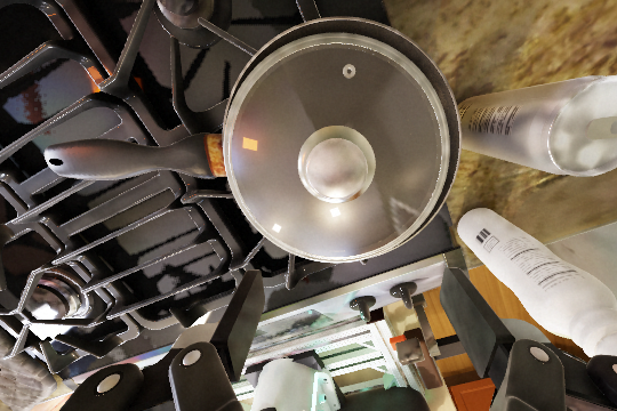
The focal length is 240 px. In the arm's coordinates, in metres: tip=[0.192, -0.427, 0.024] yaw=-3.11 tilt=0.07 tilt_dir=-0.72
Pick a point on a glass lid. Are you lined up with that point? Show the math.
Glass lid: at (344, 121)
Where the gripper would land: (353, 212)
Offset right in the picture ≈ -0.009 m
Offset up in the picture ≈ 0.072 m
Picture right, in the arm's axes = (cos(yaw), sin(yaw)) = (cos(-3.11), sin(-3.11)) = (-1.000, -0.032)
Picture up, in the arm's axes = (-sin(yaw), cos(yaw)) = (0.032, -1.000)
Move = offset right · picture right + offset up · picture up = -0.009 · (-1.000, -0.032) + 0.072 · (0.032, -1.000) = (0.011, -0.072) m
New position = tip + move = (0.192, -0.427) + (0.011, -0.072) = (0.203, -0.499) m
Length of the move = √(0.011² + (-0.072)²) = 0.073 m
Lined up (within 0.02 m)? 0.073 ≥ 0.02, so no
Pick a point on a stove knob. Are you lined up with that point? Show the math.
Stove knob: at (370, 300)
Where the gripper would land: (353, 212)
Offset right in the picture ≈ 0.033 m
Offset up in the picture ≈ -0.203 m
Picture right, in the arm's axes = (cos(yaw), sin(yaw)) = (cos(-3.11), sin(-3.11)) = (-1.000, -0.032)
Picture up, in the arm's axes = (-sin(yaw), cos(yaw)) = (0.032, -1.000)
Move = offset right · picture right + offset up · picture up = 0.033 · (-1.000, -0.032) + (-0.203) · (0.032, -1.000) = (-0.039, 0.202) m
New position = tip + move = (0.192, -0.427) + (-0.039, 0.202) = (0.153, -0.225) m
Length of the move = √((-0.039)² + 0.202²) = 0.206 m
Lined up (within 0.02 m)? 0.206 ≥ 0.02, so no
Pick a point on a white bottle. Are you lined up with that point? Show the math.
White bottle: at (510, 250)
Where the gripper would land: (353, 212)
Offset right in the picture ≈ 0.147 m
Offset up in the picture ≈ -0.042 m
Picture right, in the arm's axes = (cos(yaw), sin(yaw)) = (cos(-3.11), sin(-3.11)) = (-1.000, -0.032)
Picture up, in the arm's axes = (-sin(yaw), cos(yaw)) = (0.032, -1.000)
Move = offset right · picture right + offset up · picture up = 0.147 · (-1.000, -0.032) + (-0.042) · (0.032, -1.000) = (-0.148, 0.037) m
New position = tip + move = (0.192, -0.427) + (-0.148, 0.037) = (0.044, -0.390) m
Length of the move = √((-0.148)² + 0.037²) = 0.153 m
Lined up (within 0.02 m)? 0.153 ≥ 0.02, so no
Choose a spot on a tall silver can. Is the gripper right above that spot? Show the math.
Tall silver can: at (614, 130)
Where the gripper would land: (353, 212)
Offset right in the picture ≈ 0.147 m
Offset up in the picture ≈ 0.068 m
Picture right, in the arm's axes = (cos(yaw), sin(yaw)) = (cos(-3.11), sin(-3.11)) = (-1.000, -0.032)
Picture up, in the arm's axes = (-sin(yaw), cos(yaw)) = (0.032, -1.000)
Move = offset right · picture right + offset up · picture up = 0.147 · (-1.000, -0.032) + 0.068 · (0.032, -1.000) = (-0.145, -0.073) m
New position = tip + move = (0.192, -0.427) + (-0.145, -0.073) = (0.047, -0.500) m
Length of the move = √((-0.145)² + (-0.073)²) = 0.162 m
Lined up (within 0.02 m)? 0.162 ≥ 0.02, so no
